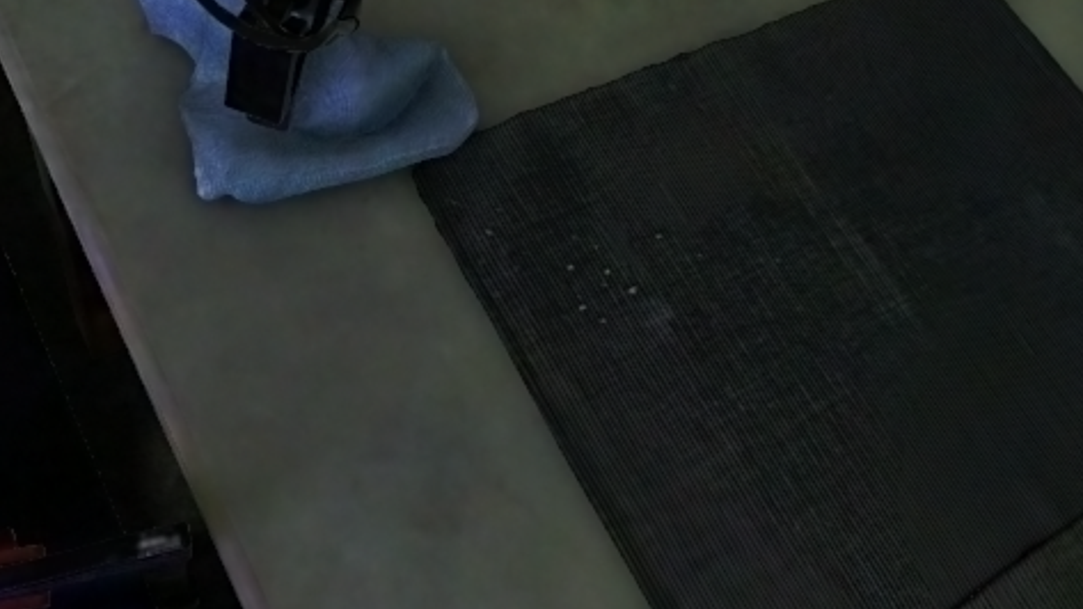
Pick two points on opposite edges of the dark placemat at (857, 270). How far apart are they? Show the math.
Real size ≈ 33.4 cm
Edge pixels: (724, 39), (1023, 558)
Size in pixels = √((1023 - 724)² + (558 - 39)²) = 599 px
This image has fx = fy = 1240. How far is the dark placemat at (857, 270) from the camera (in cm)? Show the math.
Distance = focal length · real size / size in pixels = 1240 · 33.4 / 599 = 69.1 cm
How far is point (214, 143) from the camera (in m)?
0.632
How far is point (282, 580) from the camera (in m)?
0.559
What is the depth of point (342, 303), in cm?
62.9
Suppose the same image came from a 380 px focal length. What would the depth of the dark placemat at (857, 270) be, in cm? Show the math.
Distance = focal length · real size / size in pixels = 380 · 33.4 / 599 = 21.2 cm
